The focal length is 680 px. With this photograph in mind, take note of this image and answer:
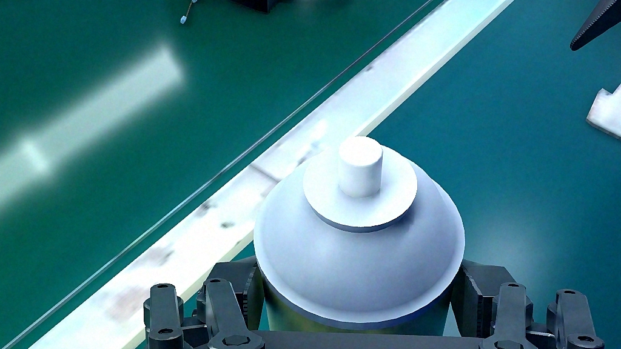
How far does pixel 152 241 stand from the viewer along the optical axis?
45.7 cm

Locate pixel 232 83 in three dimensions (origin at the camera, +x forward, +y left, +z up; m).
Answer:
(0.566, 0.065, 0.076)

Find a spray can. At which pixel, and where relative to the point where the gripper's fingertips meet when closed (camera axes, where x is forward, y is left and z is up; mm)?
(351, 245), offset (-59, 5, 12)

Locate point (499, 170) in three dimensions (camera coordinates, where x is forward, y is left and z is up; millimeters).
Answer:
(492, -137, 3)

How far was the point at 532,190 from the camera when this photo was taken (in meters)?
0.478

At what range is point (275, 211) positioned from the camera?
0.651ft

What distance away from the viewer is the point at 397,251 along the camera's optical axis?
0.599ft

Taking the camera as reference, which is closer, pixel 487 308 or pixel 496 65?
pixel 487 308

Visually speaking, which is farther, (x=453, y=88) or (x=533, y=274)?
(x=453, y=88)

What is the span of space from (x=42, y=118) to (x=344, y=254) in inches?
16.92

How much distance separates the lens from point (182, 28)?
620 millimetres

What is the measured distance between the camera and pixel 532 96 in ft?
1.790

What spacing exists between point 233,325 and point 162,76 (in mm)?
465

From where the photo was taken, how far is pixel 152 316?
0.143 m

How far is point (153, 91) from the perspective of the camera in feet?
1.844

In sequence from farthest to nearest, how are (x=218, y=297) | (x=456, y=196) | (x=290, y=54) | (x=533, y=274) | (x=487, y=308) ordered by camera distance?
(x=290, y=54)
(x=456, y=196)
(x=533, y=274)
(x=487, y=308)
(x=218, y=297)

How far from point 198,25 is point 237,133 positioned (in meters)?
0.152

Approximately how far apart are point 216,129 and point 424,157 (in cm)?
16.2
